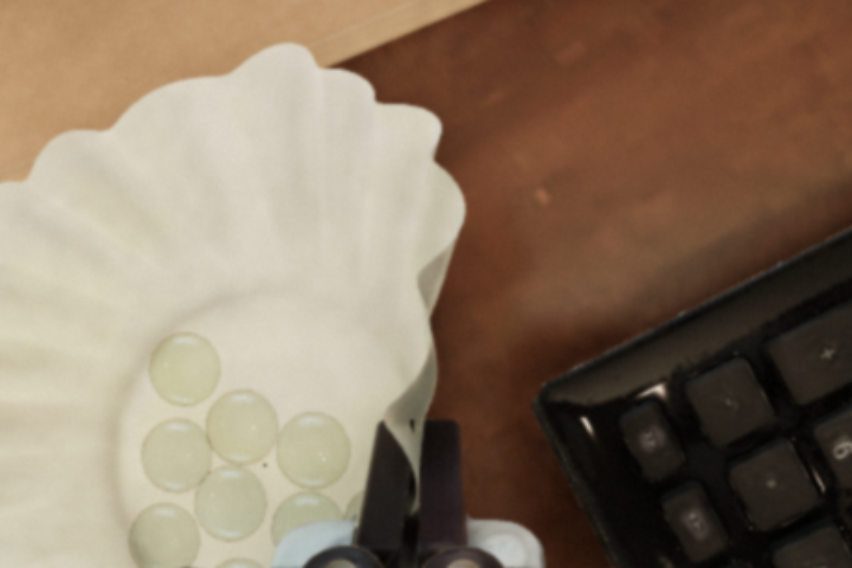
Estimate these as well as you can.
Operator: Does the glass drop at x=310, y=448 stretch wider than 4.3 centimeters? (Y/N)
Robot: N
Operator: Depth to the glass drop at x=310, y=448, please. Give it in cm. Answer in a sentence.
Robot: I'd estimate 18.8 centimeters.
